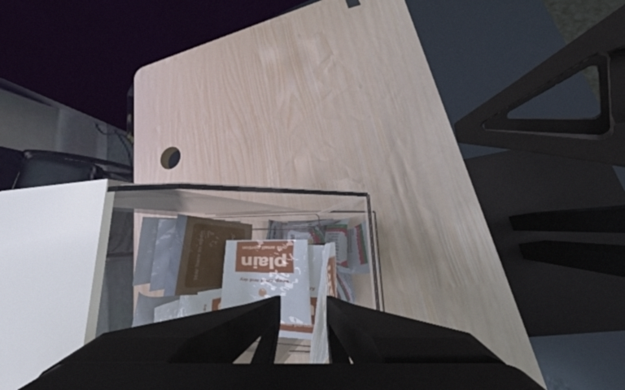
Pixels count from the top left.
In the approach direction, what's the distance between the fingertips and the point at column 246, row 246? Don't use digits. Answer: Forty-six millimetres
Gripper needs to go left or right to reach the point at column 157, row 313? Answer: Left
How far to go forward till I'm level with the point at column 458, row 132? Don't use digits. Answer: Thirty millimetres
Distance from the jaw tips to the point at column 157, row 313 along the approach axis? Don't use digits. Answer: Fifty-two millimetres
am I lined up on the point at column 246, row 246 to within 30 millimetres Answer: Nope
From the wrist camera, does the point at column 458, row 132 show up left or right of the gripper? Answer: Right
